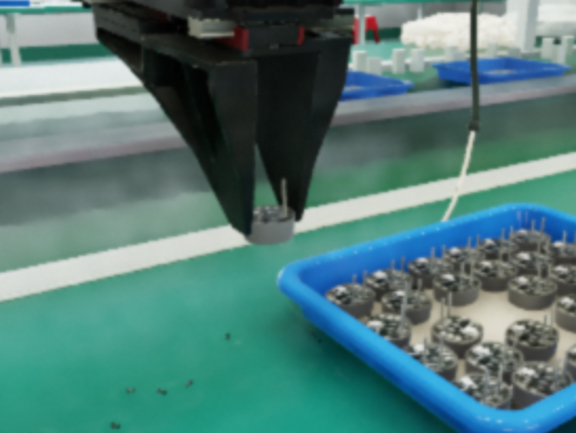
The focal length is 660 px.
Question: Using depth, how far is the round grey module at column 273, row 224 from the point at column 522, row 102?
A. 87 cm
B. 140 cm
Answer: A.

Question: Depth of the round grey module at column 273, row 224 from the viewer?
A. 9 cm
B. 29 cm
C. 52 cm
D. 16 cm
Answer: B.

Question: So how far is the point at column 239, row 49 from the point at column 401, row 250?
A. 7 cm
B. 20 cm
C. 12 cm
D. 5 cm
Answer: B.

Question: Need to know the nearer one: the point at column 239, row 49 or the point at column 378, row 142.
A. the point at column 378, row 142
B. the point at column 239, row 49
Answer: B.

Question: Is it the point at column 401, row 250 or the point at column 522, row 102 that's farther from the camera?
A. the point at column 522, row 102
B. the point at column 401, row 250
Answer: A.

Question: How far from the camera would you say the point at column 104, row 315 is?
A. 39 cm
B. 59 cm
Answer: A.

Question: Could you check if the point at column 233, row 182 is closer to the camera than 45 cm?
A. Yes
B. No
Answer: A.

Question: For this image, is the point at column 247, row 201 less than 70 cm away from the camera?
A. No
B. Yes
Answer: B.

